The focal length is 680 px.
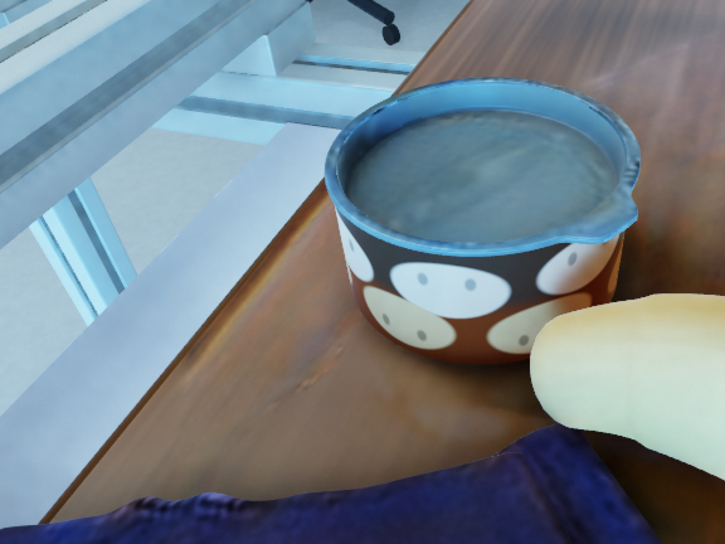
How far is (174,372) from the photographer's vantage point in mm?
154

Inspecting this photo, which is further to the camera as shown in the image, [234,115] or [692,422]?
[234,115]

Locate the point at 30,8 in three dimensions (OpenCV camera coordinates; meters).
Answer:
(-0.171, -0.136, 0.362)

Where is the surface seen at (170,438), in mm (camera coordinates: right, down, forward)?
(-39, 34, 141)

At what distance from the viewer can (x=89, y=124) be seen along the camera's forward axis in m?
0.216

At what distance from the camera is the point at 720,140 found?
0.192m

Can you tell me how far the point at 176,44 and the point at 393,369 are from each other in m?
0.170

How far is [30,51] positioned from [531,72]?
0.520 feet

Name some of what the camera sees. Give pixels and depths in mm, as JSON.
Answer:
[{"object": "patterned round container", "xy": [482, 215], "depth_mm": 139}]

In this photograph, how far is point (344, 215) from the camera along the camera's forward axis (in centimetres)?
13.9

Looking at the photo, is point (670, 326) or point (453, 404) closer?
point (670, 326)

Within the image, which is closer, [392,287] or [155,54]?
[392,287]

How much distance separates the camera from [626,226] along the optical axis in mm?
121

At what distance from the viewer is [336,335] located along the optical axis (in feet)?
0.511

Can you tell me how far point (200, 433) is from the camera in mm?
141

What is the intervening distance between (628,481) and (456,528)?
0.035 m

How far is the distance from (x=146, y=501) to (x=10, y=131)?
0.399 feet

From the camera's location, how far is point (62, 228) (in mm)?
467
